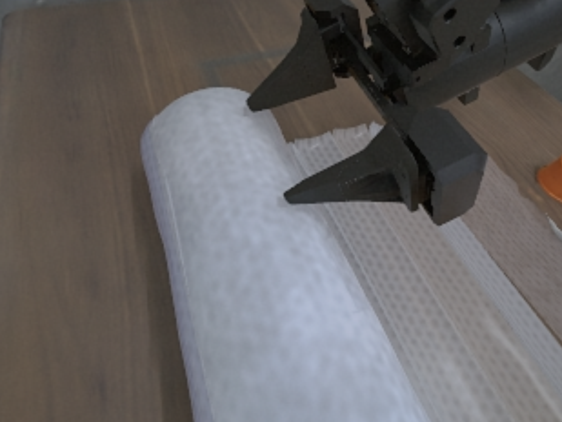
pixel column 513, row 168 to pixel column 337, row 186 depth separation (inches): 7.6
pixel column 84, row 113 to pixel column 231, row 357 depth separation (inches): 9.9
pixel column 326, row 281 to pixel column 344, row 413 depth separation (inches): 1.5
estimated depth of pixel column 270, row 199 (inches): 8.3
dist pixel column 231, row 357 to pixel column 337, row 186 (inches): 4.1
